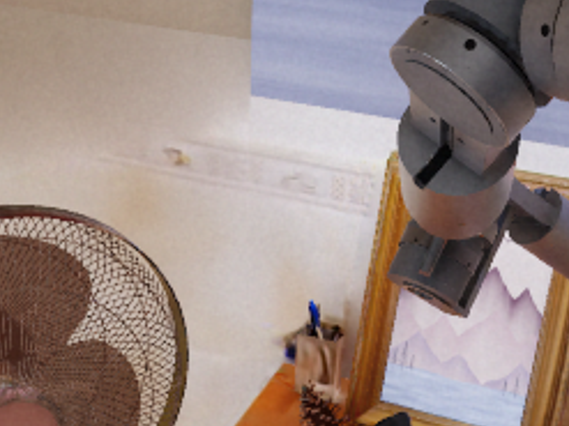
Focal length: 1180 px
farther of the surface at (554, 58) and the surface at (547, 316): the surface at (547, 316)
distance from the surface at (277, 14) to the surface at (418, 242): 0.54 metres
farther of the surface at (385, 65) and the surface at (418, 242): the surface at (385, 65)
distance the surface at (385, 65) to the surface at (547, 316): 0.39 metres
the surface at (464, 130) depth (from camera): 0.89 metres
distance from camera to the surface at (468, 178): 0.97 metres
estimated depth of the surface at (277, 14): 1.62 metres
